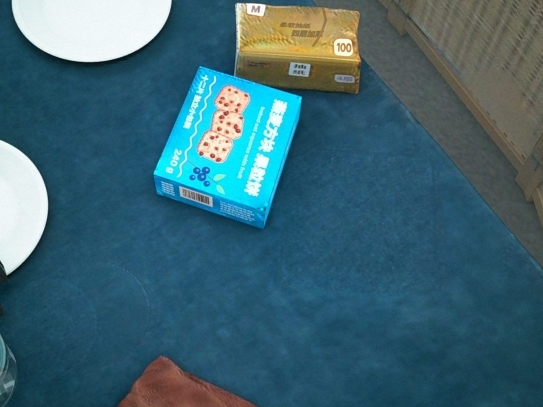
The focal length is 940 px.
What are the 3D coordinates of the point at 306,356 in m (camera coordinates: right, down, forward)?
(0.038, 0.171, 1.052)

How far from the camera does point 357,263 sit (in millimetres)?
1107

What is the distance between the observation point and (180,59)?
1224 millimetres

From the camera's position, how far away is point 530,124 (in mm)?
1871

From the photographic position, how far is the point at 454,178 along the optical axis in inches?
45.87

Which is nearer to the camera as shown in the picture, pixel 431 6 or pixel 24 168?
pixel 24 168

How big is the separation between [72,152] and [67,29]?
18.6 cm

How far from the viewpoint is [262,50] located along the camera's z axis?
1.156 metres

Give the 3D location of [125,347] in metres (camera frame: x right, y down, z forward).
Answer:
(-0.162, 0.160, 1.046)

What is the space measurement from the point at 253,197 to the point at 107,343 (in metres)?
0.231

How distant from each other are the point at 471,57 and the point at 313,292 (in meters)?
1.021

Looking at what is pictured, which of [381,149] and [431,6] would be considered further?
[431,6]

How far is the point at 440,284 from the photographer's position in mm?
1100

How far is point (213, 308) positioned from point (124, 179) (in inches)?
7.76

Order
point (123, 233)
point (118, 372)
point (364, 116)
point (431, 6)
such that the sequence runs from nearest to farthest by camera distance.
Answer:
point (118, 372), point (123, 233), point (364, 116), point (431, 6)

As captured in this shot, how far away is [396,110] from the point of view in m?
1.206

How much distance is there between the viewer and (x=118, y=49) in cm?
121.0
